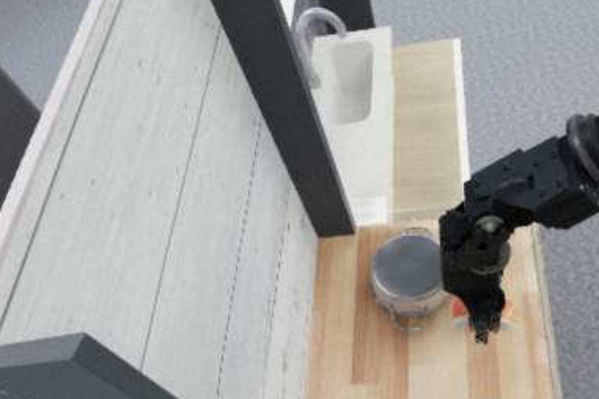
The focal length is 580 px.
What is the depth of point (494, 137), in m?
1.511
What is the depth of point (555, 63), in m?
1.597
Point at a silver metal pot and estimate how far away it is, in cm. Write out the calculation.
Location: (404, 291)
Opposite edges: (386, 241), (434, 311)
Size in pixels = sqrt((434 - 386)**2 + (311 - 241)**2) = 85 px
True size ~ 9.5 cm
Distance from the camera = focal length * true size / size in pixels = 580 * 9.5 / 85 = 64.8 cm
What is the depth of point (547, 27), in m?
1.674
